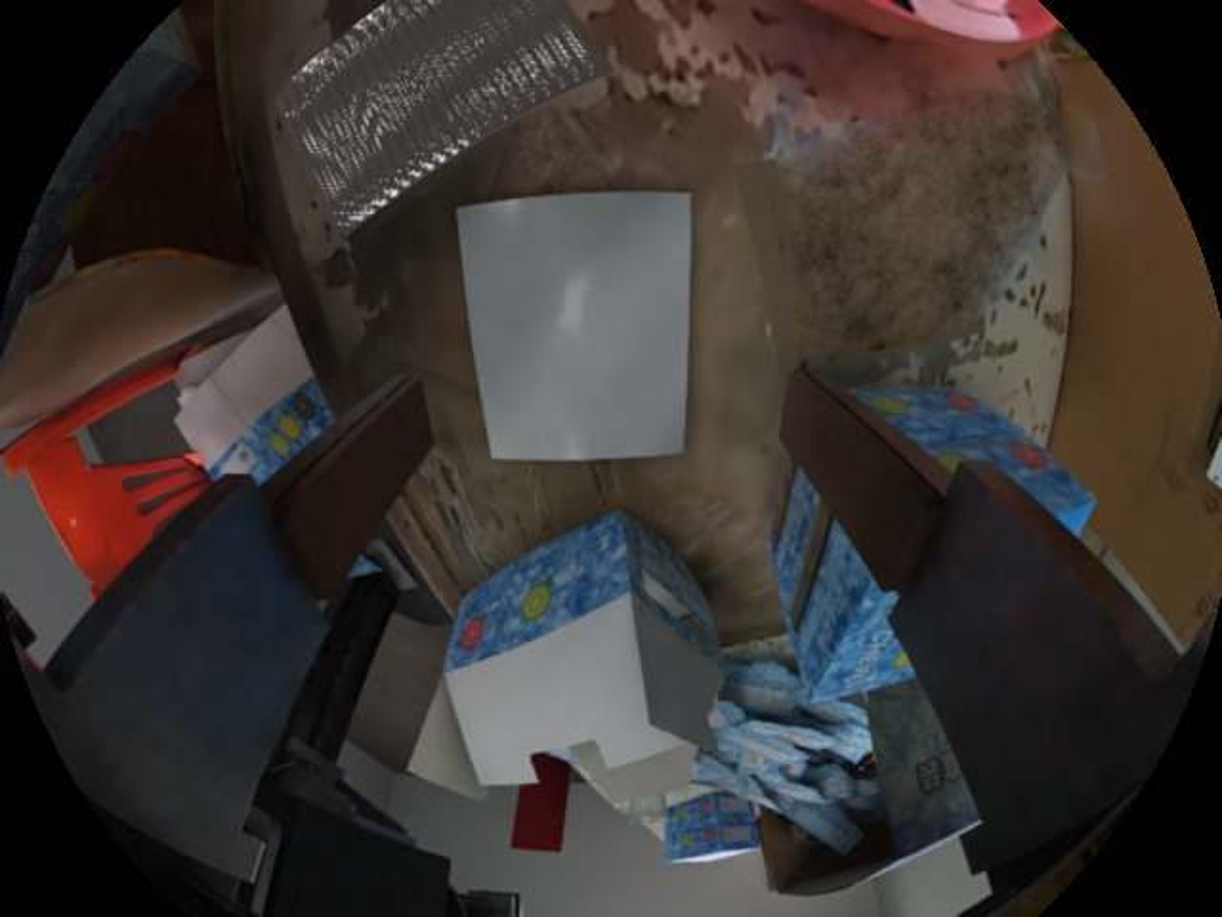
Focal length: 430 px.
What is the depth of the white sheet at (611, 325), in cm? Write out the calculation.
True size ≈ 15.2 cm
Endpoints: (469, 331), (689, 322)
Size in the image = √((689 − 469)² + (331 − 322)²) = 220 px
Depth = focal length × true size / size in the image = 430 × 15.2 / 220 = 29.7 cm
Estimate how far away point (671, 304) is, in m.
0.273
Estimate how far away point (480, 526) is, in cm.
37.7
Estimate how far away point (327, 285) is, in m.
0.260
